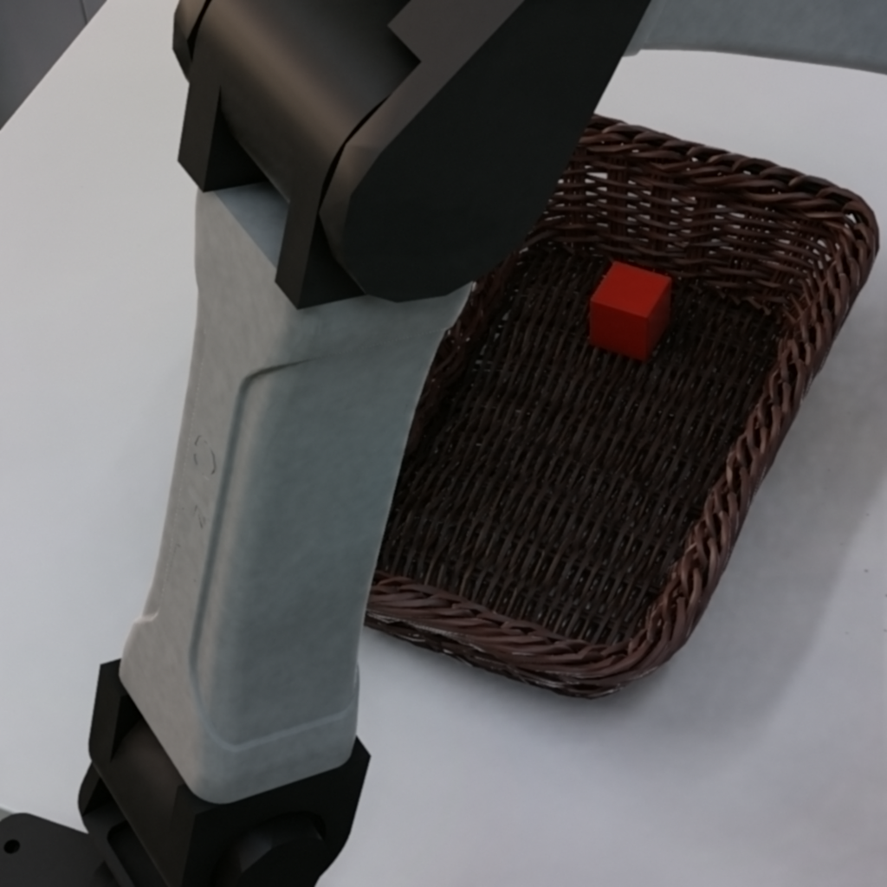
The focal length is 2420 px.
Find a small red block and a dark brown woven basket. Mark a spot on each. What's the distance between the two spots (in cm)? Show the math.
Small red block: at (631, 299), depth ≈ 110.2 cm
Dark brown woven basket: at (732, 495), depth ≈ 99.3 cm
Difference across the image ≈ 9.3 cm
Depth difference = 110.2 − 99.3 = 10.9 cm
Total distance = √(difference across the image² + depth difference²) = √(9.3² + 10.9²) = 14.3 cm
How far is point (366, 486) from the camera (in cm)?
67.9
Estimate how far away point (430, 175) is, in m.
0.576
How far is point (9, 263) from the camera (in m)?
1.203
